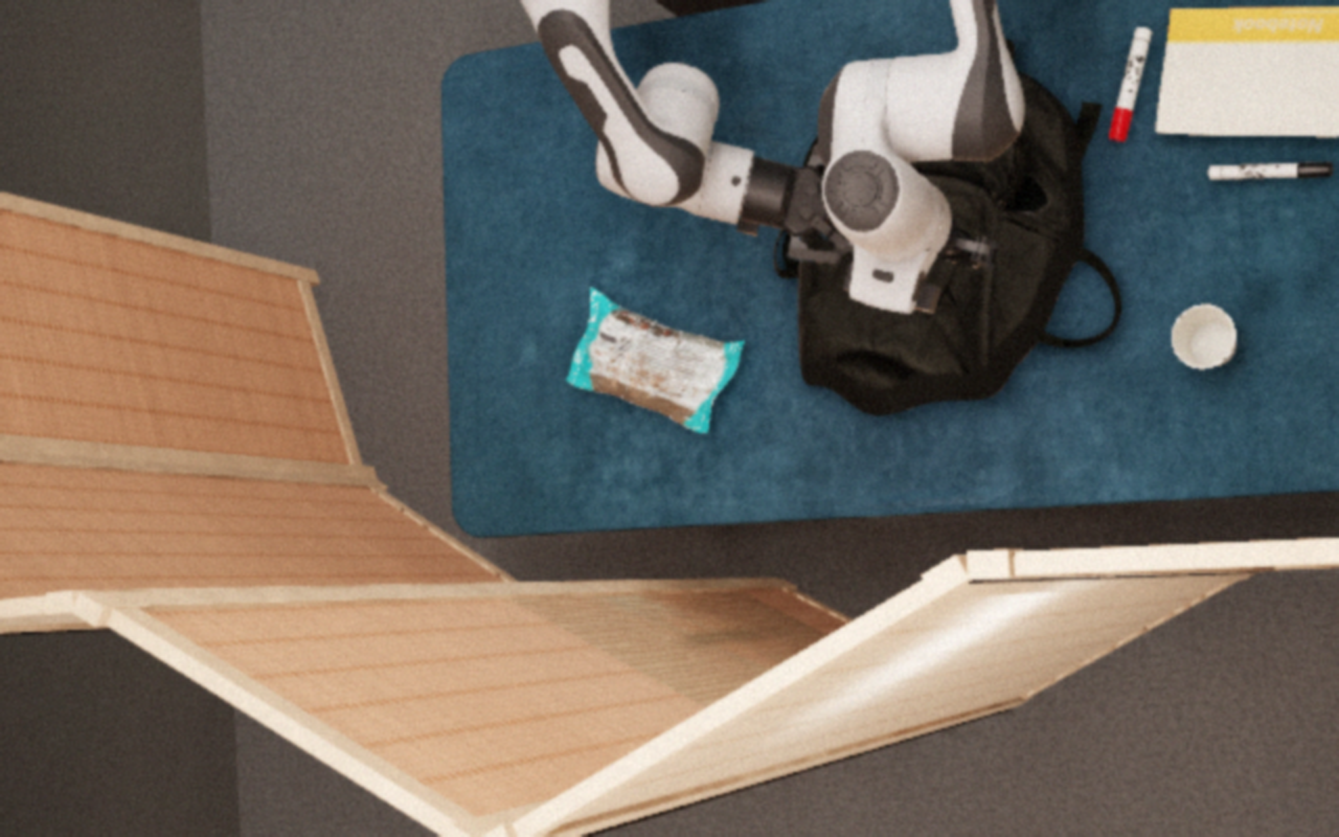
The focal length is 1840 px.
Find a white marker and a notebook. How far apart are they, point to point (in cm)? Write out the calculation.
White marker: at (1124, 120), depth ≈ 227.1 cm
Notebook: at (1264, 80), depth ≈ 220.7 cm
Offset across the image ≈ 15.7 cm
Depth offset = 227.1 - 220.7 = 6.4 cm
Total distance = √(offset across the image² + depth offset²) = √(15.7² + 6.4²) = 17.0 cm
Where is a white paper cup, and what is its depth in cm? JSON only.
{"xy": [1197, 346], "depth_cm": 223.0}
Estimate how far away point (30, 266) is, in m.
2.882
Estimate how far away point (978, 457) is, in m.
2.337
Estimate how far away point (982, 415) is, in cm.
233.9
